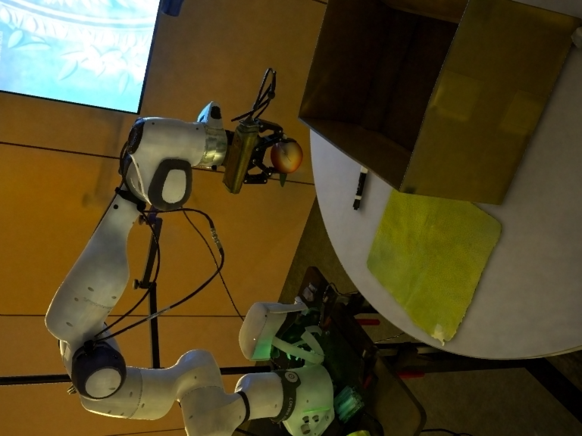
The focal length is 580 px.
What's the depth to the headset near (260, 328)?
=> 5.1 feet.
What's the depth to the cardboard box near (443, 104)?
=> 3.3 feet.
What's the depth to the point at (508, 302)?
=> 3.7 feet.
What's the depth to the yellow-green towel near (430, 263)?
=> 4.4 feet.
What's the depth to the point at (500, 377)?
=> 6.6 feet.
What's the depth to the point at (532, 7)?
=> 3.3 feet.
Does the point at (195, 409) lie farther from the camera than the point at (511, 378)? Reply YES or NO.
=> NO.
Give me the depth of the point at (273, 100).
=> 9.2 feet.
